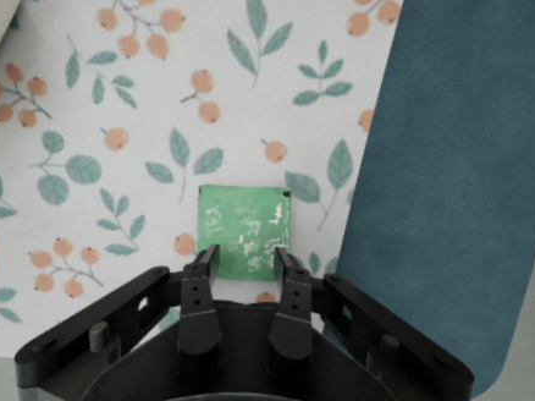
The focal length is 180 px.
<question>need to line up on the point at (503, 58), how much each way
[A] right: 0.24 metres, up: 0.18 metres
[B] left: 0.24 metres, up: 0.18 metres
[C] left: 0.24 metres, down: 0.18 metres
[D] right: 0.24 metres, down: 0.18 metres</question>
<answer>A</answer>
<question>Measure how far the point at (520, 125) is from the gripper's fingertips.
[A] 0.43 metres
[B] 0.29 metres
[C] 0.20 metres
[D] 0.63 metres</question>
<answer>B</answer>
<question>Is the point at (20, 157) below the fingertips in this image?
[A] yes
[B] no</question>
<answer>B</answer>
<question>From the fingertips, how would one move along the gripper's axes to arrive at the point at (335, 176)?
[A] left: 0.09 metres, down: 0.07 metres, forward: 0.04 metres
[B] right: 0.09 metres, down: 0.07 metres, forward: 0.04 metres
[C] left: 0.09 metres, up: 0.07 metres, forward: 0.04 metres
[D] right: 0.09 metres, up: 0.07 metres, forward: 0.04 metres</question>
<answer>D</answer>
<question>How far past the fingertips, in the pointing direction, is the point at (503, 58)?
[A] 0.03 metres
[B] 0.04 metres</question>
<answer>B</answer>
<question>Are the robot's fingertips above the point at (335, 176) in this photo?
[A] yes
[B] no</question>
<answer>B</answer>
